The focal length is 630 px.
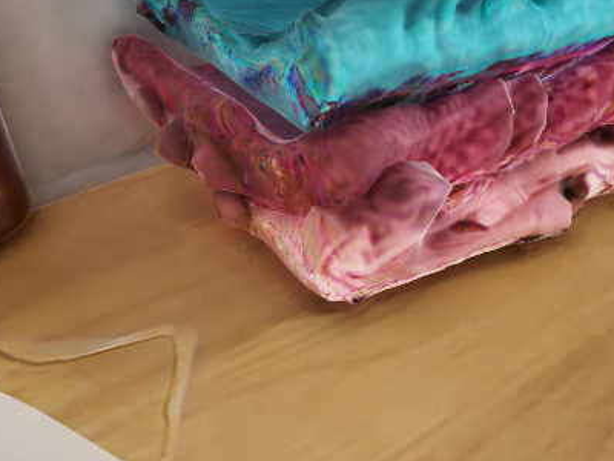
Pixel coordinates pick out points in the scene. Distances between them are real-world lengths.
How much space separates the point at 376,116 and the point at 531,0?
0.214 ft

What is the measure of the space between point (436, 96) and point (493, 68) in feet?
0.065

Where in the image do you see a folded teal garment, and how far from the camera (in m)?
(340,42), 0.179 m

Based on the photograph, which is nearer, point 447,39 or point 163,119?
point 447,39

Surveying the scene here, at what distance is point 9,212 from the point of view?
0.256m

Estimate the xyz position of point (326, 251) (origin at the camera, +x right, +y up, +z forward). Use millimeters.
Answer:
(6, -6, 197)

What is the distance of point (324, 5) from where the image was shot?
0.709 feet

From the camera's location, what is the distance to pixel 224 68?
233mm

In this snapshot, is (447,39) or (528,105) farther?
(528,105)

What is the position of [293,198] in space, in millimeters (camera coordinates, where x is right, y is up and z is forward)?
(-5, 11, 216)

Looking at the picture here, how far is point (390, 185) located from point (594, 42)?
3.80 inches

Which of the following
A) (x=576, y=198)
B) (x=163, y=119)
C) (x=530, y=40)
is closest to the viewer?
(x=530, y=40)

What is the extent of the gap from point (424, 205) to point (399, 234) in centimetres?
1.1

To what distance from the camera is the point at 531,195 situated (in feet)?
0.759

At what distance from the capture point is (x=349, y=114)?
7.72 inches

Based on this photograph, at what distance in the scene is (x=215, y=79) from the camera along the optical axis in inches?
11.68

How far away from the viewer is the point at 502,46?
19.8 cm

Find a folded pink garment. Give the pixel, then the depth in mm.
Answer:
(379,234), 187 mm

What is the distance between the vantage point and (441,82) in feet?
0.663
